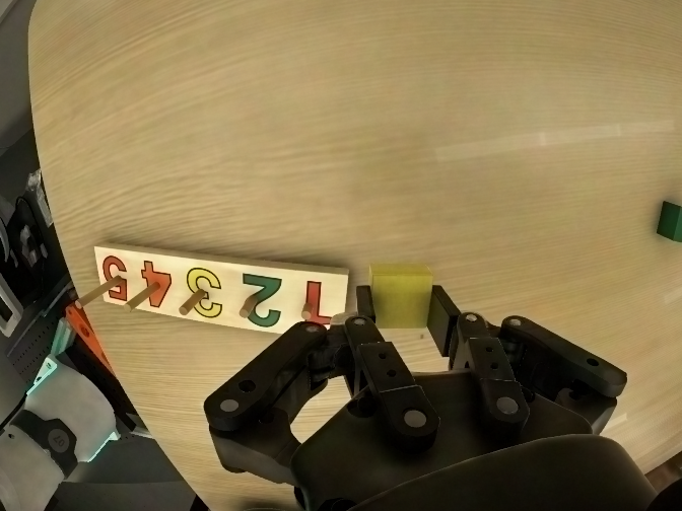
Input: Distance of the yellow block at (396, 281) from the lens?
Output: ~0.157 m.
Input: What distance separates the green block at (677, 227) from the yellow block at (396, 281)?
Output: ~0.273 m.
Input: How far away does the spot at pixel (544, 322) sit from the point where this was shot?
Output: ~0.241 m.
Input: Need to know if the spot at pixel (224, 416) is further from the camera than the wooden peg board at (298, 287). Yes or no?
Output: No.
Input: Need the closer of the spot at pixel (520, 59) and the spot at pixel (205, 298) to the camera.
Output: The spot at pixel (520, 59).
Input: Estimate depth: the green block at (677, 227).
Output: ~0.180 m.
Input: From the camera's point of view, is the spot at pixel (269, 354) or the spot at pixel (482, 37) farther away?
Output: The spot at pixel (482, 37).
